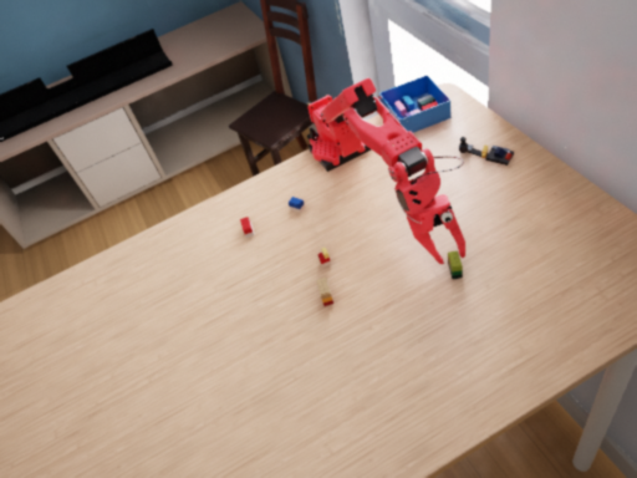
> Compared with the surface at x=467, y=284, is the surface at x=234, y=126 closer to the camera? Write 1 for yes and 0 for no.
0
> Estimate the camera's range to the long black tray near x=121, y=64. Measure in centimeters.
218
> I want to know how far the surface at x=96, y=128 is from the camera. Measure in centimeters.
206
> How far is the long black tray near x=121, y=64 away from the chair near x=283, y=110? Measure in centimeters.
68
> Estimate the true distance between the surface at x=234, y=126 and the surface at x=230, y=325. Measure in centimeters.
124
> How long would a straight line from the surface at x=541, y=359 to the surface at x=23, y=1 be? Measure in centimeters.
209
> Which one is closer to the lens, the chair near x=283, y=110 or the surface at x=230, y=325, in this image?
surface at x=230, y=325
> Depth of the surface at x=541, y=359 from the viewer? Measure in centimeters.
77
